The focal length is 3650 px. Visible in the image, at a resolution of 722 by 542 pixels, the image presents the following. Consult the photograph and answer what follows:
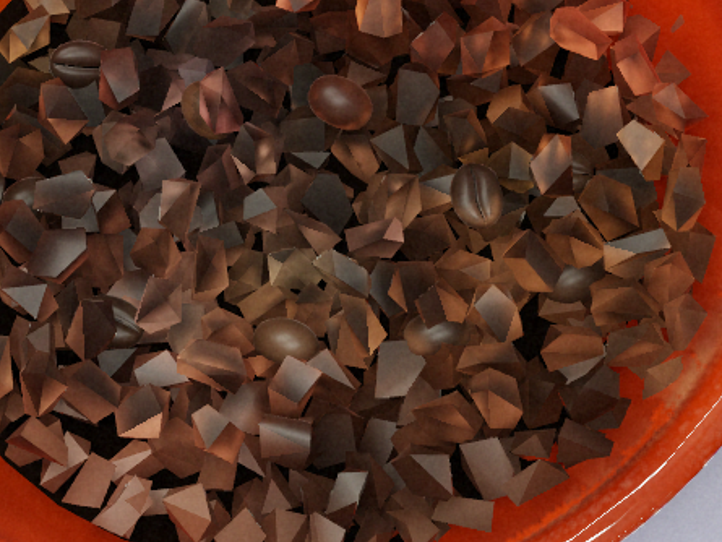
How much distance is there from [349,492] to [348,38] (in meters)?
0.074

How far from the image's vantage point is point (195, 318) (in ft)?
1.761

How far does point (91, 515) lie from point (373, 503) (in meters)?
0.043

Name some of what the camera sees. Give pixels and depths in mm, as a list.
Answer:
- dark brown chunks (372, 208): 544 mm
- coffee bean (281, 343): 531 mm

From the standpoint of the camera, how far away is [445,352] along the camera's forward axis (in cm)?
53.0

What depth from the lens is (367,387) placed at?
0.537m

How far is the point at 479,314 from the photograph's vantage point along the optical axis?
529mm

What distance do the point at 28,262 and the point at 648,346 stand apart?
0.093 meters

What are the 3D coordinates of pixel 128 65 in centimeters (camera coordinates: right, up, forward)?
(-3.5, 3.1, 54.7)

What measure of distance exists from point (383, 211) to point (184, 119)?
35 mm

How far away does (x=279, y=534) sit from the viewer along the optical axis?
1.713ft

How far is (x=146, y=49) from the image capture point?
0.563 metres

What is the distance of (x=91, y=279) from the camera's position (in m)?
0.540

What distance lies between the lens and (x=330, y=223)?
0.547 meters

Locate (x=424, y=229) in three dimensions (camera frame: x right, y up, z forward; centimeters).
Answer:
(0.9, 0.6, 54.0)
